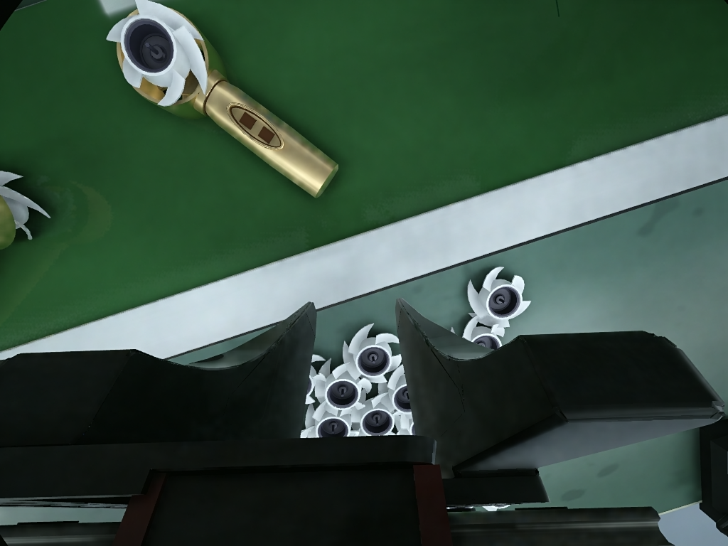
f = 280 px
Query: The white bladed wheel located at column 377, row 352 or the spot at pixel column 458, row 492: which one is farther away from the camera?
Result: white bladed wheel located at column 377, row 352
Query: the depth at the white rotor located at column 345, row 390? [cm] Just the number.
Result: 20.5
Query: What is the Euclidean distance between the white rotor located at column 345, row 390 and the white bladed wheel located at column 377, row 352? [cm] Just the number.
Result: 3.7
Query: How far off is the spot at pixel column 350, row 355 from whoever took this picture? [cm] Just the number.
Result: 20.5
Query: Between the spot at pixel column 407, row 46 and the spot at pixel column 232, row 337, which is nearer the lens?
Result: spot at pixel column 407, row 46
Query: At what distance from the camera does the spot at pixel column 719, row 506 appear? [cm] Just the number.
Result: 24.2
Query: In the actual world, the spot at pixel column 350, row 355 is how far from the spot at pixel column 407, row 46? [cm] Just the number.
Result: 20.6
